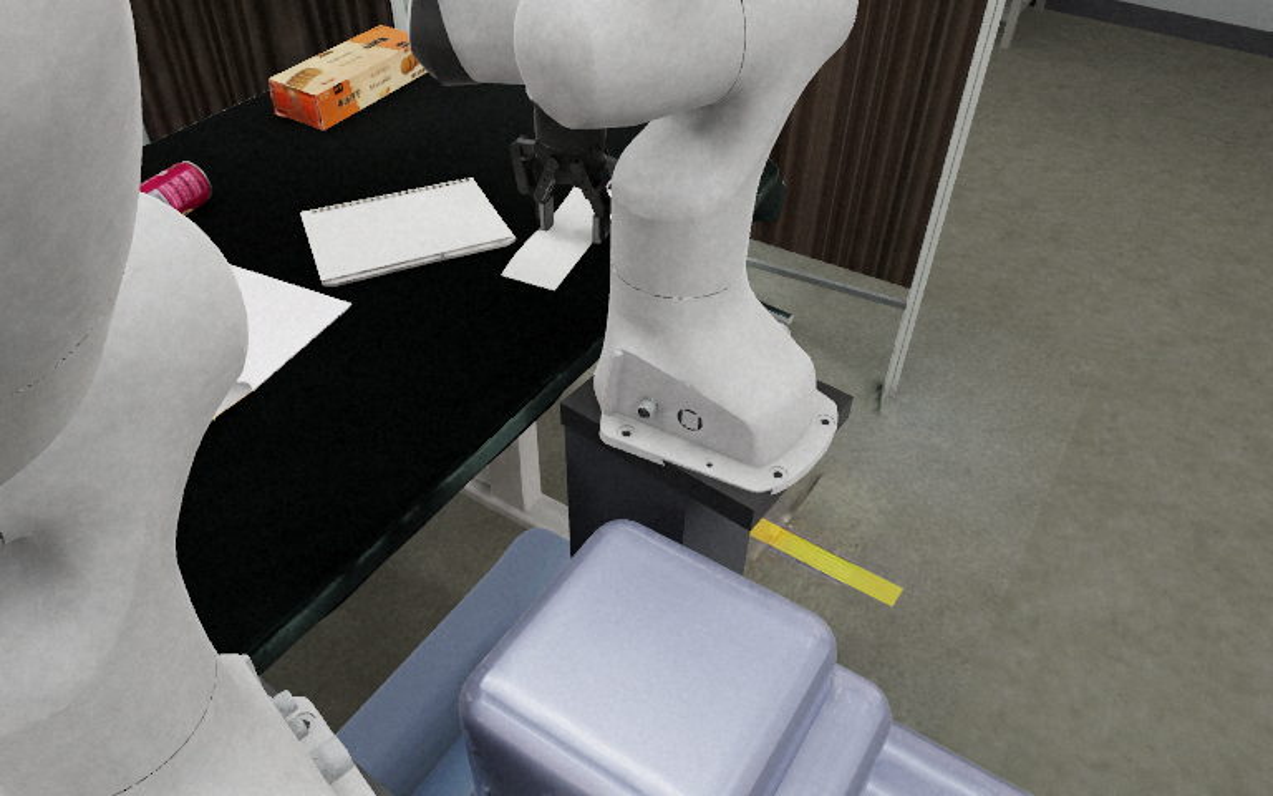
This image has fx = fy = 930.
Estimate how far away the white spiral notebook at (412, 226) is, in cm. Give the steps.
Real size ≈ 21.0 cm
Edges: (311, 250), (493, 207)
Size in the image = √((493 − 311)² + (250 − 207)²) = 187 px
Distance = focal length × real size ÷ size in the image = 930 × 21.0 ÷ 187 = 104.4 cm
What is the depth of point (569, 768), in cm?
58.6
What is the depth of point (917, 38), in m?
1.501
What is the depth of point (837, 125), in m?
1.644
